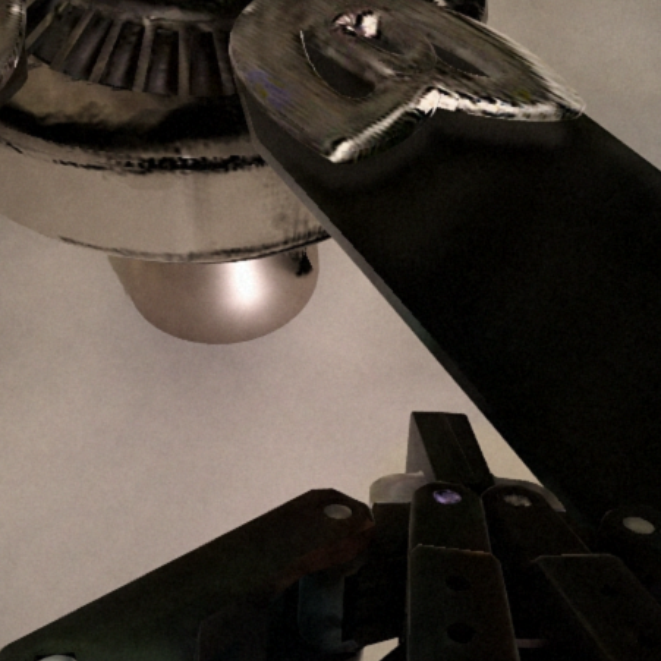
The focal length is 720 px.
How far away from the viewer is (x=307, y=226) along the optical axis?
1.034ft

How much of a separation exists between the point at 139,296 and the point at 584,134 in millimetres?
330

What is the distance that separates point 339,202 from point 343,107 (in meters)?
0.04

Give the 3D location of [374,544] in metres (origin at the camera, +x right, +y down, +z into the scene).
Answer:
(0.007, 0.034, 0.114)

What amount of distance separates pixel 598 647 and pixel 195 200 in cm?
23.8

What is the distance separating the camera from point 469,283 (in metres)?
0.19

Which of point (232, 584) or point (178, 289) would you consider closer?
point (232, 584)

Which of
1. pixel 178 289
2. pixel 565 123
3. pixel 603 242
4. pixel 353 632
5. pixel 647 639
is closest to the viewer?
pixel 647 639

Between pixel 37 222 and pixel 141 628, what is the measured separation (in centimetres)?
26.2

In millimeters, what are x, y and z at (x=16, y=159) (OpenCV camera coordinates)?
(-122, -67, 283)

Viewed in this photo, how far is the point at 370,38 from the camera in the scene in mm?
277

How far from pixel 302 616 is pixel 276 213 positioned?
209 mm

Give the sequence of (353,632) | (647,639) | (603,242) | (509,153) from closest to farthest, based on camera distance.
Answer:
(647,639)
(353,632)
(603,242)
(509,153)

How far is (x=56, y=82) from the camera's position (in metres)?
0.29

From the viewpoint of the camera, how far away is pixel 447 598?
0.284ft

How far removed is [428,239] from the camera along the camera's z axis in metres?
0.20

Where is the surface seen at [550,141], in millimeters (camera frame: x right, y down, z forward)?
(77, -66, 250)

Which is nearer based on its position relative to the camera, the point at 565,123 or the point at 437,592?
the point at 437,592

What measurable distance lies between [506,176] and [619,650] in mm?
172

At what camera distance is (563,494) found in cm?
14.8

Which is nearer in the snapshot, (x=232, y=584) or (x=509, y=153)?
(x=232, y=584)

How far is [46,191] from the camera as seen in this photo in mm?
292

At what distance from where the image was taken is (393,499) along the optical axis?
0.13 metres
